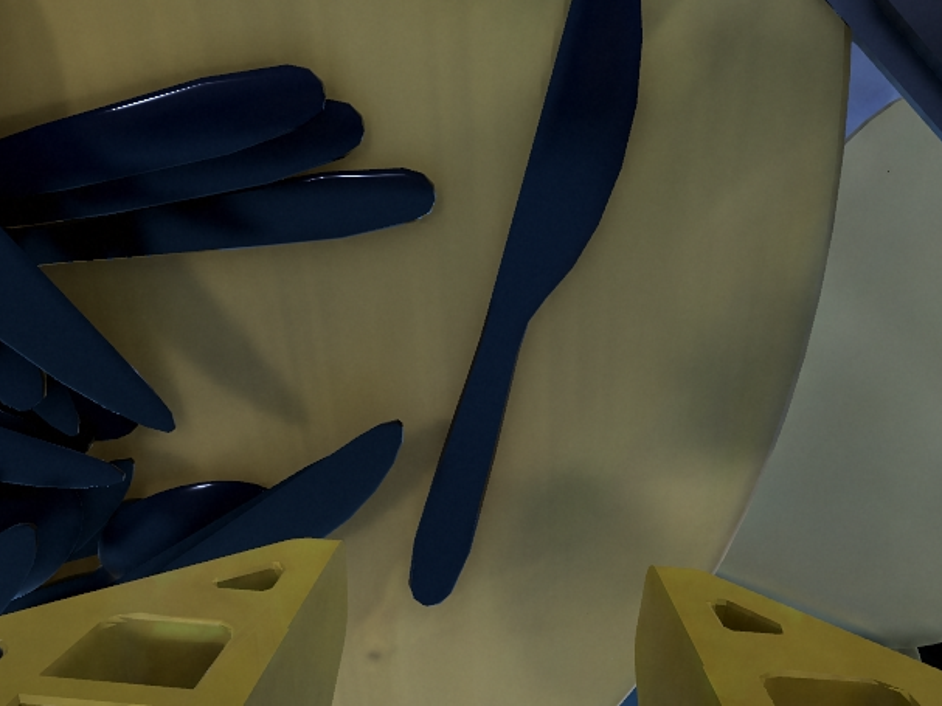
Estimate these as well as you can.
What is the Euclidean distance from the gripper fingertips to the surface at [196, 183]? ~0.102 meters
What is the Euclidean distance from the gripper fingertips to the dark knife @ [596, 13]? ~0.101 meters
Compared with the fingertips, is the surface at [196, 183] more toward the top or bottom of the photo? top
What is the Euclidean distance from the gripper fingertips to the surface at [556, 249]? ~0.091 meters
